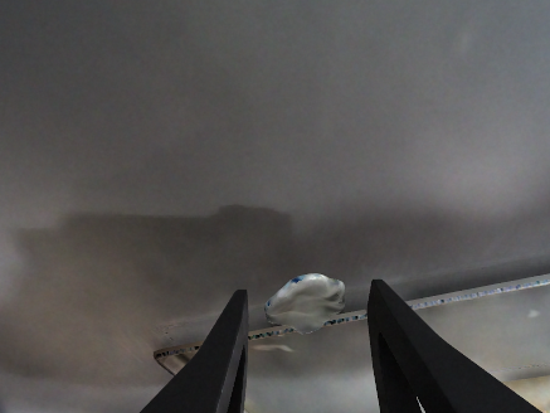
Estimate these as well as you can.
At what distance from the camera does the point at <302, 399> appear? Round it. 32 cm
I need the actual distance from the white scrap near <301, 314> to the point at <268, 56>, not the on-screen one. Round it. 8 cm
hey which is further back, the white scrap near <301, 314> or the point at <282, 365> the point at <282, 365>
